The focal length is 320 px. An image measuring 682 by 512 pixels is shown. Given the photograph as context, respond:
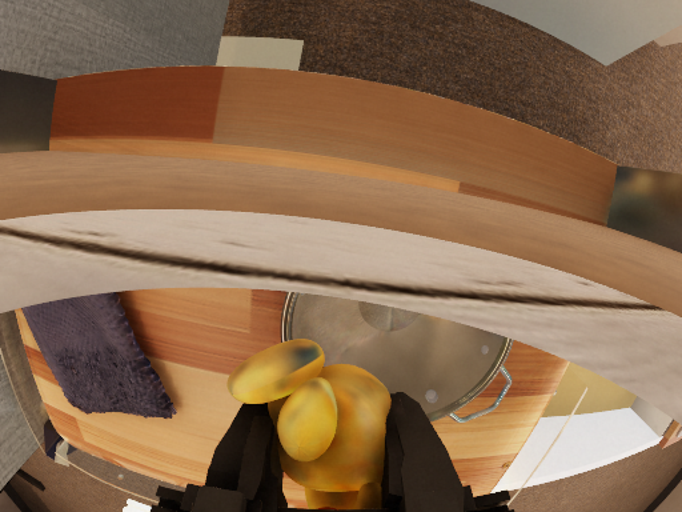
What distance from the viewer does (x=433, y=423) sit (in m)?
0.18

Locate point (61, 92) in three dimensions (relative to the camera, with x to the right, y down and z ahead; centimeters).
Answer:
(-15.4, -9.0, 11.5)

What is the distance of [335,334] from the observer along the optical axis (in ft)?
0.48

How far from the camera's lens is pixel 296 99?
12.6 cm

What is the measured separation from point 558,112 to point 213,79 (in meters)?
0.81

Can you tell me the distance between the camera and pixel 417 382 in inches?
5.82

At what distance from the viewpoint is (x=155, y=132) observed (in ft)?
0.41

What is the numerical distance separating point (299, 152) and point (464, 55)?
65.9 cm

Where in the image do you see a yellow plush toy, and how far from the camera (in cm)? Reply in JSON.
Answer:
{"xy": [340, 456], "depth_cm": 7.5}

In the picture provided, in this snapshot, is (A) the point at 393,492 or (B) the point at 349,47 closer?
(A) the point at 393,492

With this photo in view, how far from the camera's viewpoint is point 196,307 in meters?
0.15

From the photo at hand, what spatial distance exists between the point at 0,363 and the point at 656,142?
1413 mm

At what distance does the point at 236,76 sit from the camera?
0.399 feet

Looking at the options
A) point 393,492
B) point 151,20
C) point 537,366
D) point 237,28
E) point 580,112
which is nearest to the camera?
point 393,492

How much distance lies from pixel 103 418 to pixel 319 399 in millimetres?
218

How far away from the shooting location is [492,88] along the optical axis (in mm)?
598

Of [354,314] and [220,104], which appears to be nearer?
[220,104]

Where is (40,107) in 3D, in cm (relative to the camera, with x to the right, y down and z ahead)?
(-16.1, -8.0, 10.7)

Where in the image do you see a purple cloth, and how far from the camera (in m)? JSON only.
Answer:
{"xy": [84, 331], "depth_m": 0.149}
